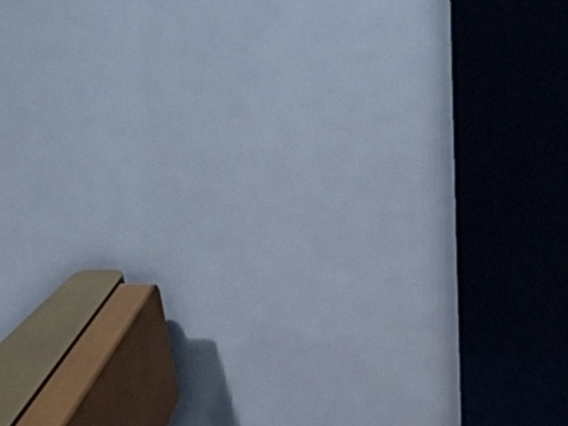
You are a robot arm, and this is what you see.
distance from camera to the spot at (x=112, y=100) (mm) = 75
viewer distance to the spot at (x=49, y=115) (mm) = 76
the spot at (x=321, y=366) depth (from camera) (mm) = 75
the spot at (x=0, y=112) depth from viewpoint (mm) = 77
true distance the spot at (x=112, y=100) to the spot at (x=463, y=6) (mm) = 33
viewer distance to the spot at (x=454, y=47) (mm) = 62
